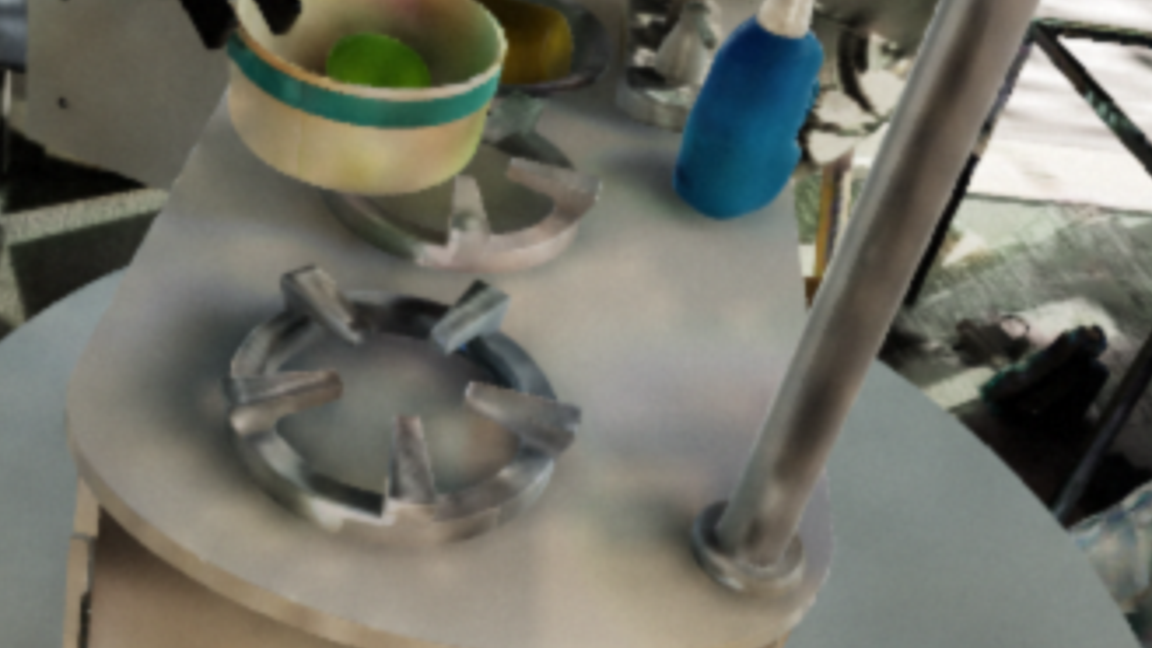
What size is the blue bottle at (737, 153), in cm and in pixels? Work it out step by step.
Real size ≈ 10.1 cm
Opposite edges: (711, 219), (784, 35)
Apparent size = √((784 - 711)² + (219 - 35)²) = 198 px
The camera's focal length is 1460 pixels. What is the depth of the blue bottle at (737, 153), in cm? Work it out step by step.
Distance = focal length × real size / apparent size = 1460 × 10.1 / 198 = 74.5 cm
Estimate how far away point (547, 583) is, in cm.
52.2
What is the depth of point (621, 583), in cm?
53.0
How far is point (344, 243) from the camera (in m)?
0.663
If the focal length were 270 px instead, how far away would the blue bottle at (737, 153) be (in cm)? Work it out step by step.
Distance = focal length × real size / apparent size = 270 × 10.1 / 198 = 13.8 cm
